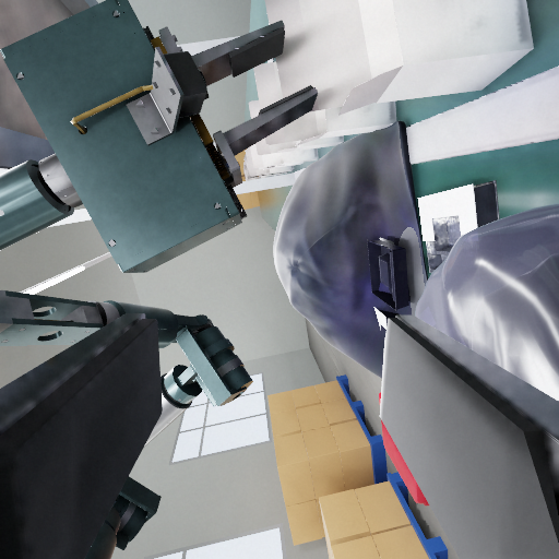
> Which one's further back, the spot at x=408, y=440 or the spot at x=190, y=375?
My answer is the spot at x=190, y=375.
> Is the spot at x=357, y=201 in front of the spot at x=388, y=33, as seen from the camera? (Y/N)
N
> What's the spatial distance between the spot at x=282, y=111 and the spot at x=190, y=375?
Around 39.5 cm, point to point.
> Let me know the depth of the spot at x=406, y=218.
The spot at x=406, y=218 sits about 42.5 cm away.
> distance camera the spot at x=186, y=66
Roughly 17.5 cm.
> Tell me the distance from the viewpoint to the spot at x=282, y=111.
Depth: 21.5 cm.
